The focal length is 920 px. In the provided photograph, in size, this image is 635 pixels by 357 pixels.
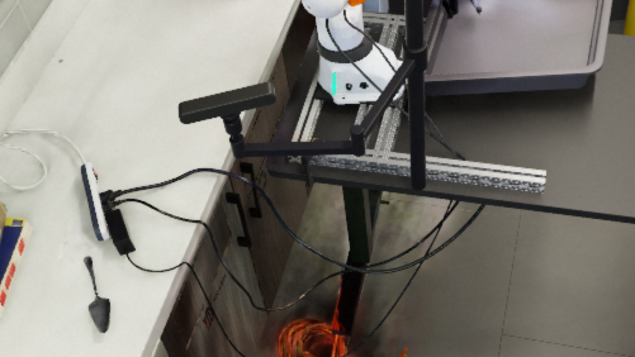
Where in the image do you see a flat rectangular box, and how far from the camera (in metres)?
[14, 233], 2.090 metres

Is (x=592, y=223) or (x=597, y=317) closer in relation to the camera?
(x=597, y=317)

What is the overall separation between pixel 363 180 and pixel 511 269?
1.01 metres

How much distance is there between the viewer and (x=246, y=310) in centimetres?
260.4

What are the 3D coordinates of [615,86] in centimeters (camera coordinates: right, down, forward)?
(74.0, -22.8, 226.2)

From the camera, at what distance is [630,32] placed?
11.173 feet

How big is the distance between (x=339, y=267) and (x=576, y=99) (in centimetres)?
108.7

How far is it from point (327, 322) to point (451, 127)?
0.94 meters

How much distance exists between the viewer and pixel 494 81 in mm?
2178

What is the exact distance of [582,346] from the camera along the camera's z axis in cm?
276.1

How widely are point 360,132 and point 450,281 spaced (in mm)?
1409

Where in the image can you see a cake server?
[96,310]

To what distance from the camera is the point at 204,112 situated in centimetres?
161.7

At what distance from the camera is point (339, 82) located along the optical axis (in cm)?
224.6

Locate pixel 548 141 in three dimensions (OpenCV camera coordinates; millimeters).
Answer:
(549, -89, 2171)

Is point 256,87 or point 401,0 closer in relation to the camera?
point 256,87

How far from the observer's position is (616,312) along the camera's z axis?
2.82m

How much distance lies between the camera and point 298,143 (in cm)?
170.8

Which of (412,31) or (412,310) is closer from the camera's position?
(412,31)
